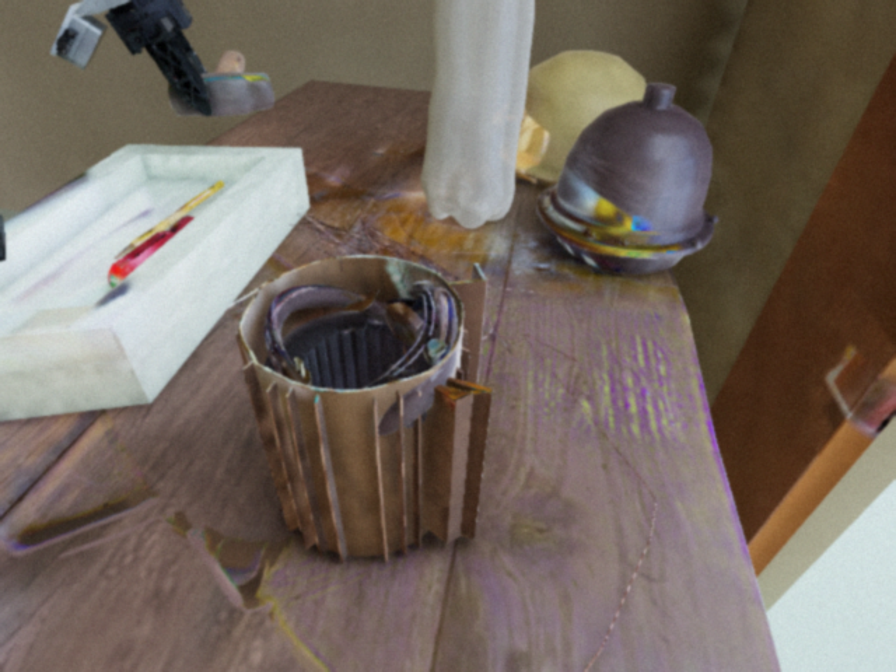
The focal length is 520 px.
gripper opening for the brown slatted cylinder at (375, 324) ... 11.5 centimeters
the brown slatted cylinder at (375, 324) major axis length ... 17.5 centimeters
